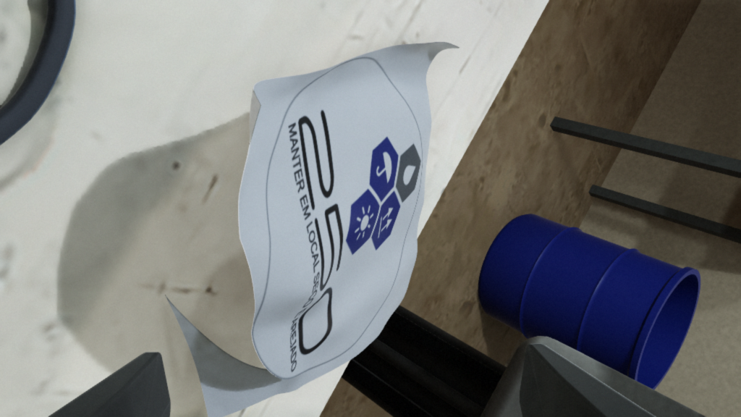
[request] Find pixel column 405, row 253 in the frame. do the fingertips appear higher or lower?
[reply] Lower.
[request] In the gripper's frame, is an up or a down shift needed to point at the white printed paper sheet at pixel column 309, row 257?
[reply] down
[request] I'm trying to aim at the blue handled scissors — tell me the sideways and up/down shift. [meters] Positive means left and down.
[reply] (0.075, -0.044)
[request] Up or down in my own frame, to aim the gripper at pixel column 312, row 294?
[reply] down
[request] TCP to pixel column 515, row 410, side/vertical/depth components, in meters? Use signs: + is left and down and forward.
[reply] (-0.114, 0.235, 0.219)
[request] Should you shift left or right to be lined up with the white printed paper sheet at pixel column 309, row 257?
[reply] left
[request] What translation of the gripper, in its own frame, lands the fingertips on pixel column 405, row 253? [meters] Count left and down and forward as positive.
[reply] (-0.026, 0.064, 0.149)
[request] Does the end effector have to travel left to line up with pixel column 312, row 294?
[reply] Yes.
